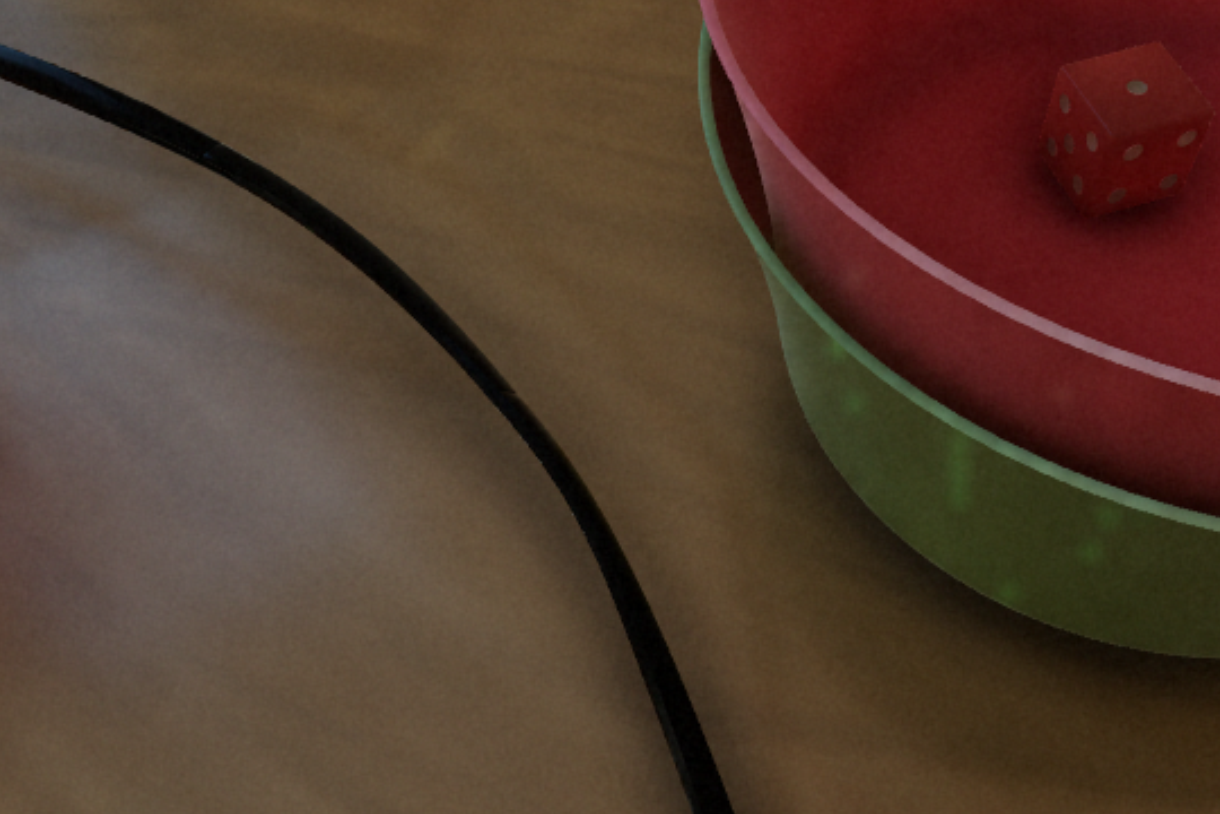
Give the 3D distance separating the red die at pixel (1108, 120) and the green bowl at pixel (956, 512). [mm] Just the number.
57
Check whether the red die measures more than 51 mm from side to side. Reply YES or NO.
NO
